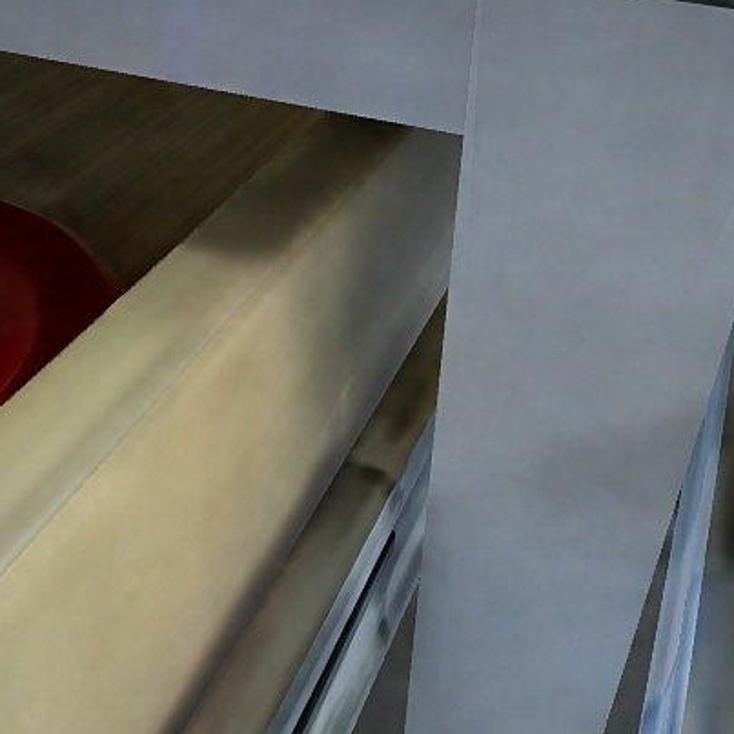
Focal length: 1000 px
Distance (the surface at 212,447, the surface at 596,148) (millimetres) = 50
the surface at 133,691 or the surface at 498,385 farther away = surface at 498,385
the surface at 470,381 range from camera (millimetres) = 125
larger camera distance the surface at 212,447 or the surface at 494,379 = surface at 494,379
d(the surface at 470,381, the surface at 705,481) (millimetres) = 44
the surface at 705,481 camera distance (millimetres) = 145
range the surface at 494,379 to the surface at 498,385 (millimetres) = 1
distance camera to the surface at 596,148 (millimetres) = 103
